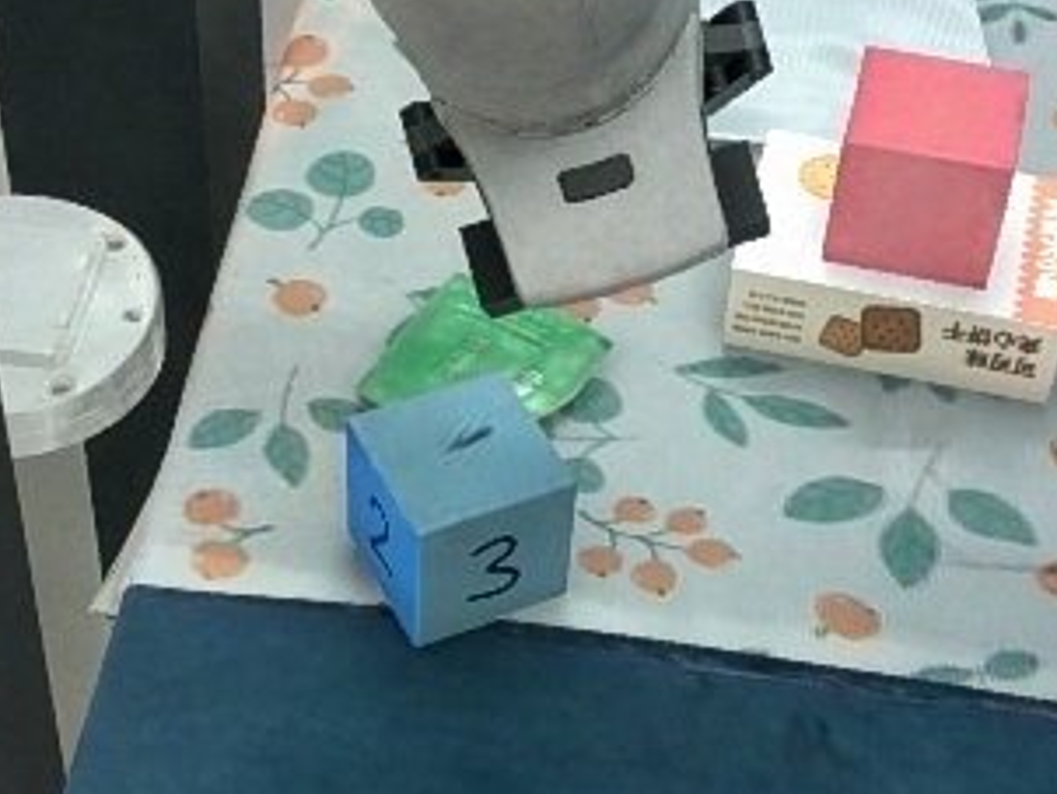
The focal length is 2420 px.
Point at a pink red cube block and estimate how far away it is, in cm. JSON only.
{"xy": [929, 180], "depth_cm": 100.5}
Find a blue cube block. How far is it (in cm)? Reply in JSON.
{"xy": [456, 470], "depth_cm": 93.4}
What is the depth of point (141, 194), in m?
1.60
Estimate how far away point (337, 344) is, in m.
1.08
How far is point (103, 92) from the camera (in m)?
1.54
